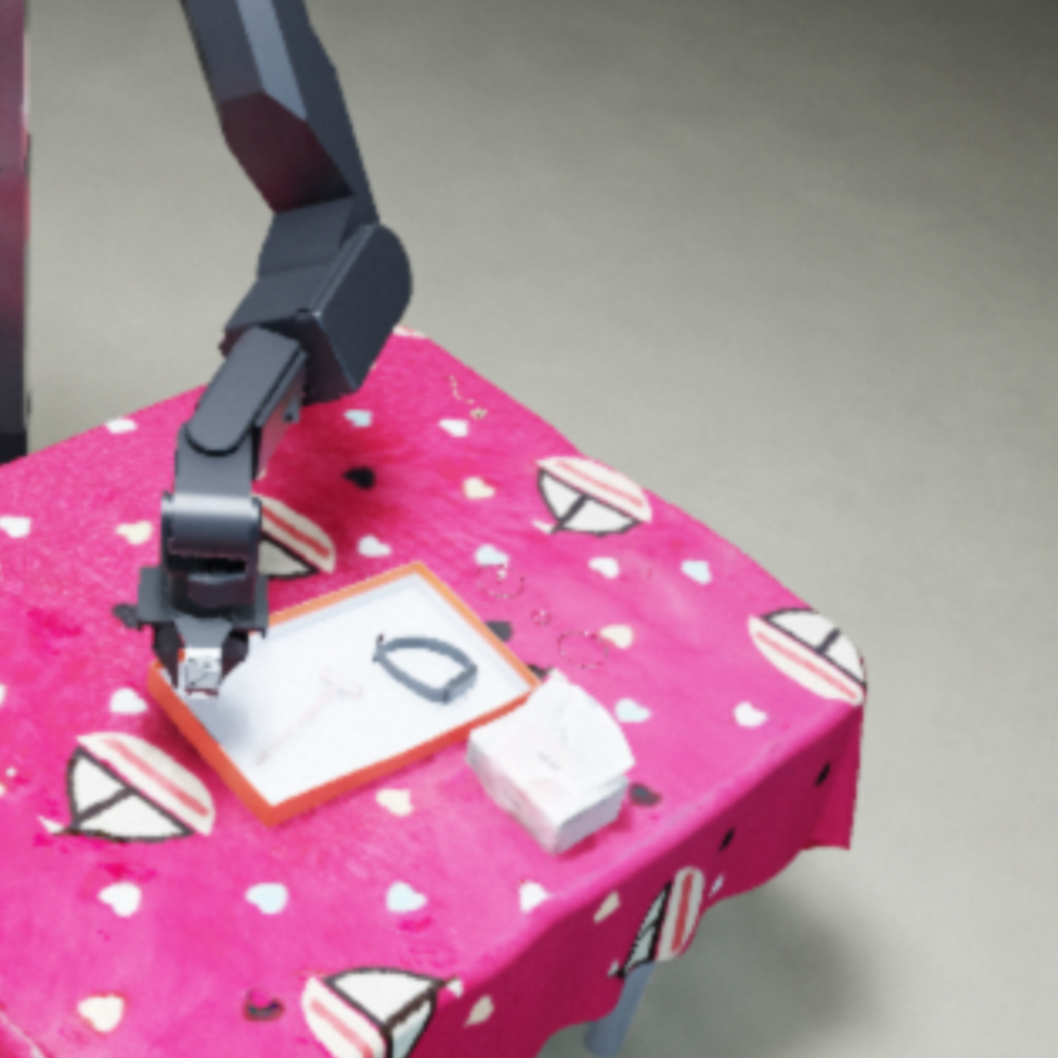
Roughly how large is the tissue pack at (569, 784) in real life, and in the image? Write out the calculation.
Physical span ≈ 12.6 cm
Edges: (518, 708), (598, 828)
Span in the image = √((598 − 518)² + (828 − 708)²) = 144 px
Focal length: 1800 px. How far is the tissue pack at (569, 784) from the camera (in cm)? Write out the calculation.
Depth = focal length × physical span ÷ span in the image = 1800 × 12.6 ÷ 144 = 157.5 cm
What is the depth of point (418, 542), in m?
1.793
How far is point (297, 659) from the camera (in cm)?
163.8
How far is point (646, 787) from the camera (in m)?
1.623
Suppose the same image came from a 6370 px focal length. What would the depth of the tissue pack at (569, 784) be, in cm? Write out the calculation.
Depth = focal length × physical span ÷ span in the image = 6370 × 12.6 ÷ 144 = 557.4 cm
